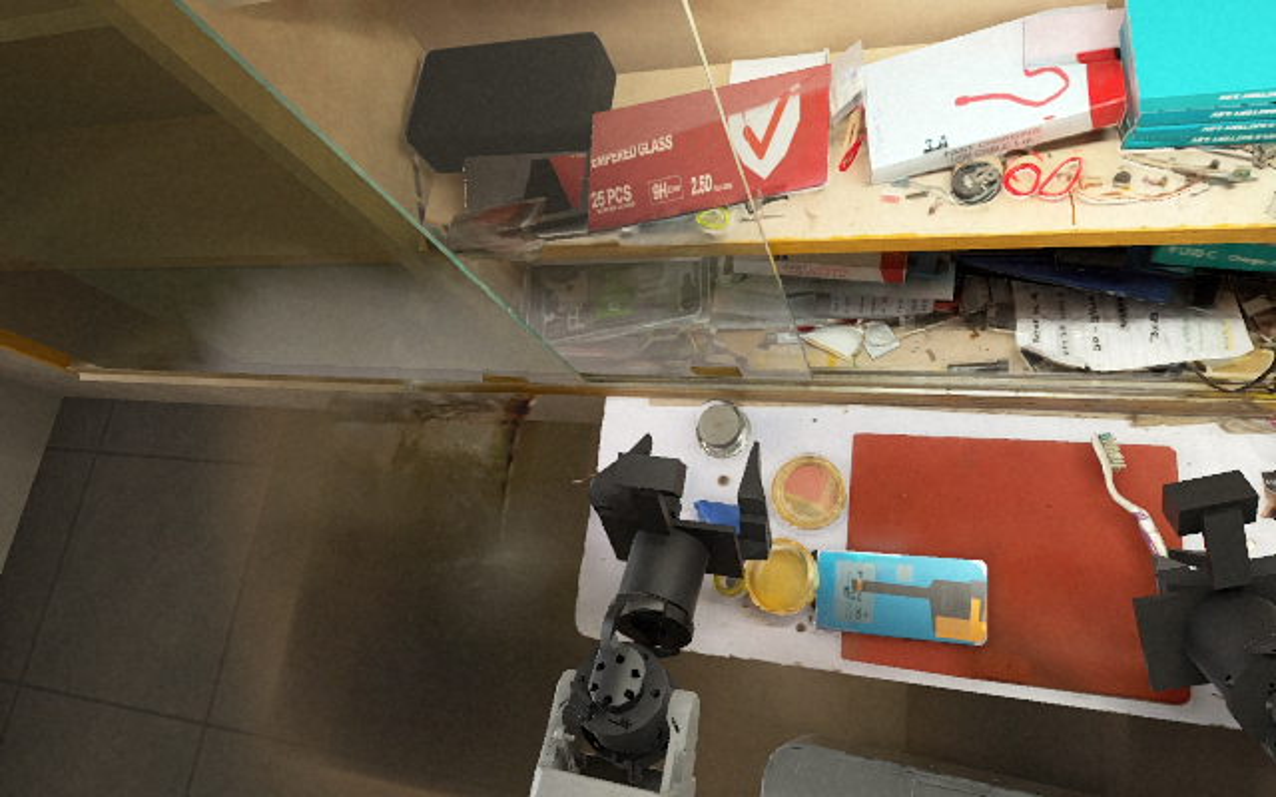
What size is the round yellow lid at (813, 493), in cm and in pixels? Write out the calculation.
True size ≈ 6.9 cm
Endpoints: (769, 493), (847, 493)
Size in the image = 847 - 769 = 78 px
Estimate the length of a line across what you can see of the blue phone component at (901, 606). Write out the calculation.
True size ≈ 6.6 cm
Endpoints: (899, 637), (905, 556)
Size in the image = sqrt((905 - 899)^2 + (637 - 556)^2) = 81 px
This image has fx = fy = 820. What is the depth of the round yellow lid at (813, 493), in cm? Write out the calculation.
Depth = focal length * true size / size in the image = 820 * 6.9 / 78 = 72.5 cm
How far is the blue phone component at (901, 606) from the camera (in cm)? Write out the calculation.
Depth = focal length * true size / size in the image = 820 * 6.6 / 81 = 66.8 cm
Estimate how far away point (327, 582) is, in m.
1.671
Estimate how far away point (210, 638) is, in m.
1.714
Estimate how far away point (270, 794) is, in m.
1.562
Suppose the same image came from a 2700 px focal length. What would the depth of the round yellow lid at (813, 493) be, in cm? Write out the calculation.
Depth = focal length * true size / size in the image = 2700 * 6.9 / 78 = 238.8 cm
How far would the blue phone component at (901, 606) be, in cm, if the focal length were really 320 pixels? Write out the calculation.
Depth = focal length * true size / size in the image = 320 * 6.6 / 81 = 26.1 cm
